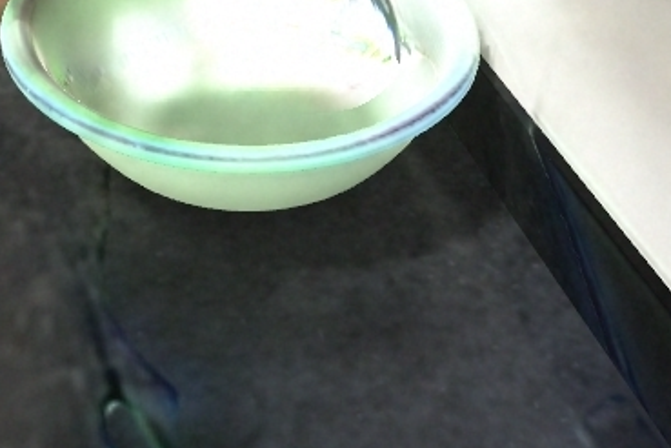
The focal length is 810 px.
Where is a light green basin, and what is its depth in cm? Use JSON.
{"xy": [262, 117], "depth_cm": 55.1}
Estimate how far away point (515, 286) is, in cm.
46.6
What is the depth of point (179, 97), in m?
0.558
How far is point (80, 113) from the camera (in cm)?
40.0
